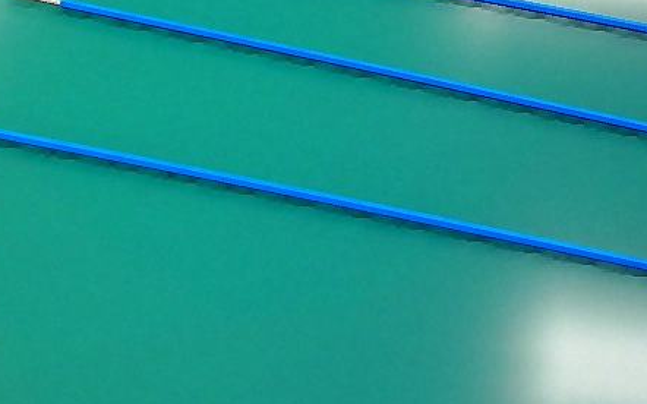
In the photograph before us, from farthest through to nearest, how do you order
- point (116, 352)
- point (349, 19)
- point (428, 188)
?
point (349, 19), point (428, 188), point (116, 352)

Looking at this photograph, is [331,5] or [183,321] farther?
[331,5]

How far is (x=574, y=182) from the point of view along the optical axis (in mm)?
162

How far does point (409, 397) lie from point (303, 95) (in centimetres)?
5.4

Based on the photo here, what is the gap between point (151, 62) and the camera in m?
0.171

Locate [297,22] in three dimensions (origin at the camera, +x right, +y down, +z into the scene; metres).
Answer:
(-0.004, -0.030, 0.180)

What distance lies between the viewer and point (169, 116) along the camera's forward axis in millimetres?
163

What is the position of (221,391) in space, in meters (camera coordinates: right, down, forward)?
(-0.013, 0.023, 0.133)

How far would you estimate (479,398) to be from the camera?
13.7 centimetres

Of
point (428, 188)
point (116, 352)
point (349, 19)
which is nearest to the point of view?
point (116, 352)

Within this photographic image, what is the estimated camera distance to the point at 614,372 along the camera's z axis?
141 millimetres

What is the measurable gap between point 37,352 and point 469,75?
0.271 ft

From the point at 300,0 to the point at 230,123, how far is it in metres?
0.032

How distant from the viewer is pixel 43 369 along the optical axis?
0.133 m

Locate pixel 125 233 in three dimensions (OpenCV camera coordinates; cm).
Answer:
(-2.7, 0.4, 14.8)

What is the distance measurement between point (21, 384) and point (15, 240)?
0.023 meters

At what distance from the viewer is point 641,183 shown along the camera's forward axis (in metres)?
0.163

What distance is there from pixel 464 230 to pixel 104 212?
0.165 feet

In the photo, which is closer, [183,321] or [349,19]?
[183,321]

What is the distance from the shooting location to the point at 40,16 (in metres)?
0.175

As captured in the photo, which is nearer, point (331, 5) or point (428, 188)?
point (428, 188)

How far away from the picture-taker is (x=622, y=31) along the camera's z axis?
0.186 m

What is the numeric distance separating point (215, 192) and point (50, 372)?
3.6 cm
